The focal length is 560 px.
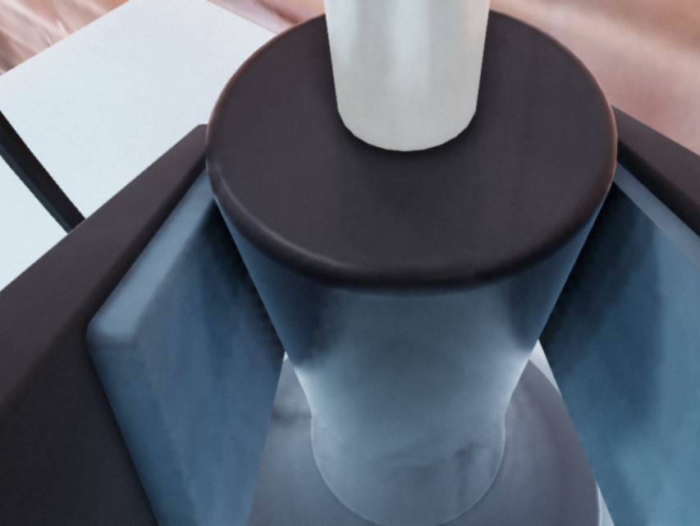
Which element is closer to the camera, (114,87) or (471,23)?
(471,23)

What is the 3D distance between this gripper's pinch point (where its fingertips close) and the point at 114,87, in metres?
0.232

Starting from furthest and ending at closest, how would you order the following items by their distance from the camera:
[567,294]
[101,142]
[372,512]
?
[101,142], [372,512], [567,294]

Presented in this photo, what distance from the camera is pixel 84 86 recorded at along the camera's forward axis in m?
0.260

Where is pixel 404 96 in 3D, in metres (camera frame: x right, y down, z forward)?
(0.004, -0.011, 0.037)

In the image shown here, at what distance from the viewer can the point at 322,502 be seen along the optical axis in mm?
109

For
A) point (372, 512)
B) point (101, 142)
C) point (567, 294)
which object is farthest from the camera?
point (101, 142)

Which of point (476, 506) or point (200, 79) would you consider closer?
point (476, 506)

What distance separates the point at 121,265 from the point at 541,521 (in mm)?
113

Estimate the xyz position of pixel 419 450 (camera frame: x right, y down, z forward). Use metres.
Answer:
(0.009, 0.023, 0.069)

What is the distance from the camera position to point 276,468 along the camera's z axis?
0.421 feet

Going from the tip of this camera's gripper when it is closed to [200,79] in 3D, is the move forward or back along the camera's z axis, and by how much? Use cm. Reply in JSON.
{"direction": "forward", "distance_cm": 18.6}

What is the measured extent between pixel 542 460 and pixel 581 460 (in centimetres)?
2.0

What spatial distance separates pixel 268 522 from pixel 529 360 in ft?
0.268

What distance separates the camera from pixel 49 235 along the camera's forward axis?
212 millimetres

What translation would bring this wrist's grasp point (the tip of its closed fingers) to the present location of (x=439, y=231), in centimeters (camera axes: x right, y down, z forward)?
(-0.1, 0.2, -3.4)

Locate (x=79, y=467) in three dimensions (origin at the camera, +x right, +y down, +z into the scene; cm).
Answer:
(-1.5, 1.1, 3.1)

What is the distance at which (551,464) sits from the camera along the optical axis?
4.97 inches

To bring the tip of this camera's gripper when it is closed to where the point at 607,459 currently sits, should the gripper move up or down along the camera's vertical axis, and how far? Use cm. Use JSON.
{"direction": "down", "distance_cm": 2.2}

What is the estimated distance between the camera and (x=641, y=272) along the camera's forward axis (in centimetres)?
4.1

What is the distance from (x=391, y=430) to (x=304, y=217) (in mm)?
33

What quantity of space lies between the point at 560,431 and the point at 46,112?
0.802ft

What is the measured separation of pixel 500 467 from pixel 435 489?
0.081 ft

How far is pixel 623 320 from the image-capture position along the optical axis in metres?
0.045

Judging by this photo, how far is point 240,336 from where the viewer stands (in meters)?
0.053

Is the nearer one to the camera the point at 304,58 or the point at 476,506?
the point at 304,58

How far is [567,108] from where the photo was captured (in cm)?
4.3
